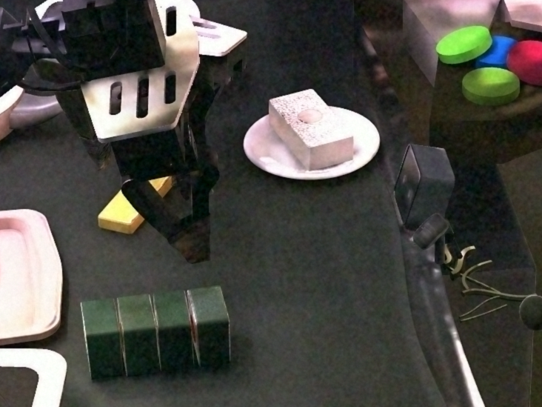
Input: From the green sushi slice at (172, 355), how far is the olive green disc at (486, 81) in feet?
Output: 2.0 feet
Input: the camera and the bright green disc at (470, 44) more than 10 feet apart? Answer yes or no.
Output: No
Input: Roughly how far is the bright green disc at (470, 44) from point (221, 199) in the actual scene in feet?
Output: It comes to 1.5 feet.
Input: Compute the depth of the olive green disc at (486, 81) in camera coordinates. Measure in feet.
Output: About 6.1 feet.
